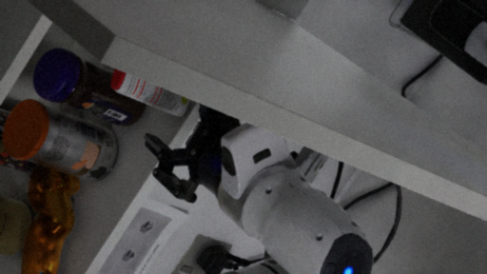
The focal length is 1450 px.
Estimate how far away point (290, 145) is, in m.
2.332
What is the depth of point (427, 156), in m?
1.181
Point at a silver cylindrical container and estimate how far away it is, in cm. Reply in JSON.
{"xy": [82, 146], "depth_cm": 180.3}
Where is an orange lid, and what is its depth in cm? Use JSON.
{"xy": [17, 126], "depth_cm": 178.7}
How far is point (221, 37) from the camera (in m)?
1.152
